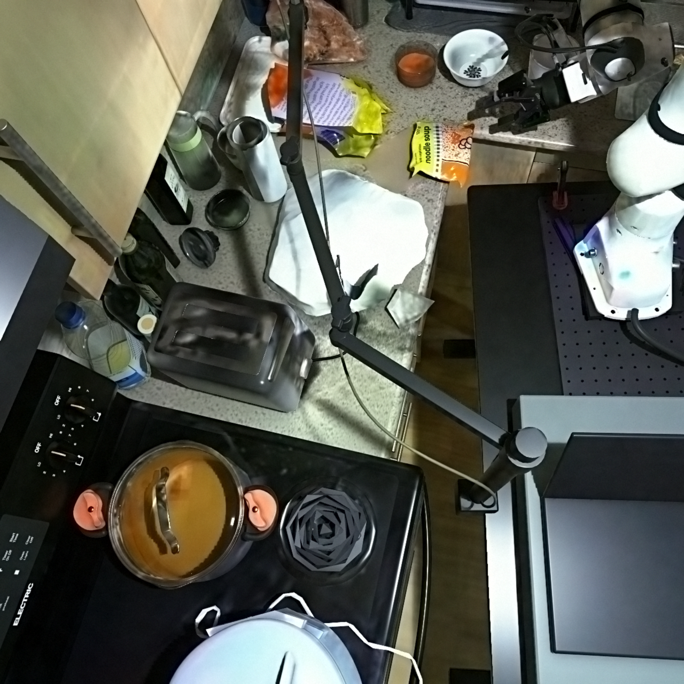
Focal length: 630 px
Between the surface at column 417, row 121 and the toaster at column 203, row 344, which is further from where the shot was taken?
The surface at column 417, row 121
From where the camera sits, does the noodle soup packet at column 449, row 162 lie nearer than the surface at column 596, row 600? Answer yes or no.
No
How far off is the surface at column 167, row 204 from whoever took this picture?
1.3 meters
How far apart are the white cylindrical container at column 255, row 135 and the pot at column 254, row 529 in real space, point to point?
0.8 meters
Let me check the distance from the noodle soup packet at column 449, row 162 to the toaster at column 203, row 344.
0.7 meters
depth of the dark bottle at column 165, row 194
1.3 meters
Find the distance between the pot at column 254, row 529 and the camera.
1.0 meters
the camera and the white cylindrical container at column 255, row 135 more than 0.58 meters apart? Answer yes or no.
Yes
